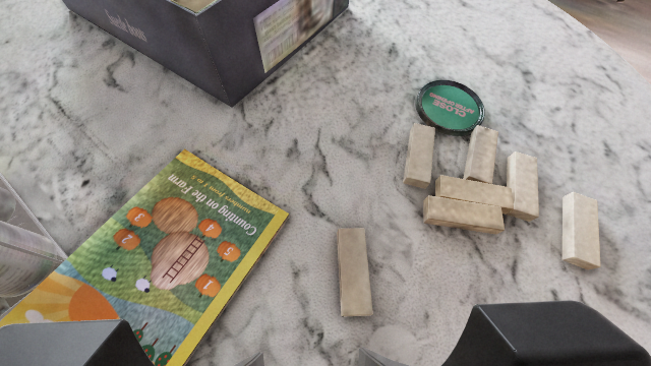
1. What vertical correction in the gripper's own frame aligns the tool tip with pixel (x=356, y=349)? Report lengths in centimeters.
8.4 down
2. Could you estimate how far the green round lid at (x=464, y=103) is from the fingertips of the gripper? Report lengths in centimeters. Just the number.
34.9
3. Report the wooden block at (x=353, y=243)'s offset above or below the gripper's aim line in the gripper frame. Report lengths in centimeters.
1.5 down
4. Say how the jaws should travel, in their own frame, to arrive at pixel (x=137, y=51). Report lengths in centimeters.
22.3 to the left, 16.3 up, 32.6 forward
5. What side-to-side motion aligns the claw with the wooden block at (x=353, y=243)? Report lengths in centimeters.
4.0 to the right
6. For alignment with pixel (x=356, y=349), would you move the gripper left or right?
right
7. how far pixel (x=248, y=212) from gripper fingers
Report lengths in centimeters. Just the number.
16.4
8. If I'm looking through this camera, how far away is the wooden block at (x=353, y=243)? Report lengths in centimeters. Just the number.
26.6
